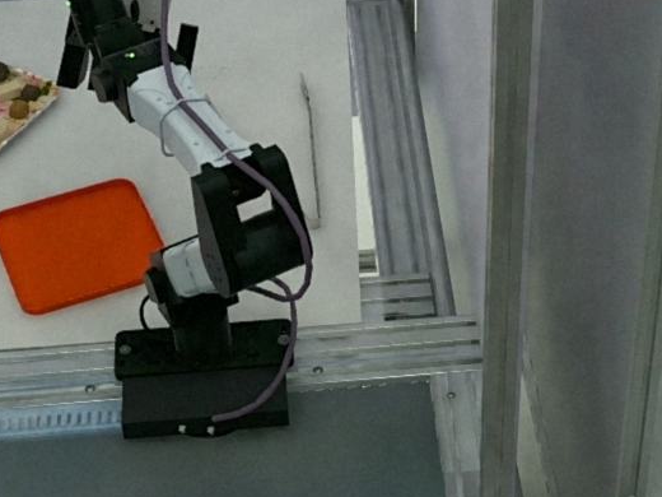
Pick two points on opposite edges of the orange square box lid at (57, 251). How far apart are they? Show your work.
True size ≈ 18.8 cm
Opposite edges: (5, 267), (153, 223)
Size in pixels = √((153 - 5)² + (267 - 223)²) = 154 px
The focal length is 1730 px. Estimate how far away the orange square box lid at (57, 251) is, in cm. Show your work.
Distance from the camera = focal length × true size / size in pixels = 1730 × 18.8 / 154 = 211.2 cm
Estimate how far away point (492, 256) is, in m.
1.575
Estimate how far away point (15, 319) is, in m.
2.038
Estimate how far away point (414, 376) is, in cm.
196.8
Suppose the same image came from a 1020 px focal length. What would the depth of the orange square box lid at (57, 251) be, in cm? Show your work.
Distance from the camera = focal length × true size / size in pixels = 1020 × 18.8 / 154 = 124.5 cm
